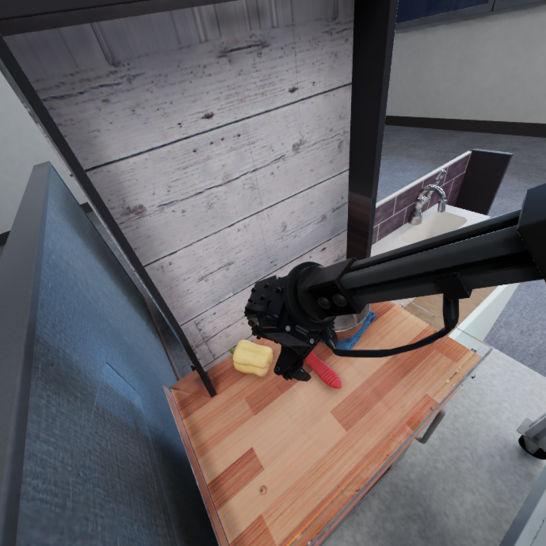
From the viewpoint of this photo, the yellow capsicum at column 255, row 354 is 15.6 inches away.
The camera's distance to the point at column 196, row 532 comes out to 15.2 inches.
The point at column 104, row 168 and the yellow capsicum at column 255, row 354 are 11.9 inches apart.
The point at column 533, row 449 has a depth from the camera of 27.5 inches.
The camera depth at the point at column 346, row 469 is 12.1 inches.
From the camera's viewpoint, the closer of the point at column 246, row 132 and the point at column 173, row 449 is the point at column 246, row 132.
